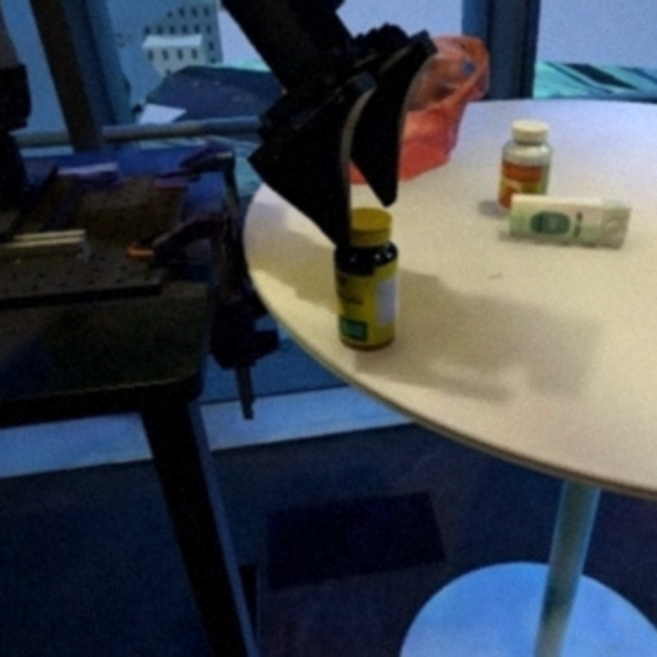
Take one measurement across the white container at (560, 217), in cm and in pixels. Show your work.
Physical span: about 9.3 cm
Opposite edges: (509, 214), (602, 221)
Apparent span = sqrt((602 - 509)^2 + (221 - 214)^2) = 93 px
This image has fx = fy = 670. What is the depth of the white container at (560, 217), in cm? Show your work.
Depth = focal length * physical span / apparent span = 670 * 9.3 / 93 = 67.0 cm
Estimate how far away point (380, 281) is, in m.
0.502
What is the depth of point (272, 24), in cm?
41.6
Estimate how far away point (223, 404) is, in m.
2.145
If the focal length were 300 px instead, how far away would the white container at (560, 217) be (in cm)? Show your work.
Depth = focal length * physical span / apparent span = 300 * 9.3 / 93 = 30.0 cm
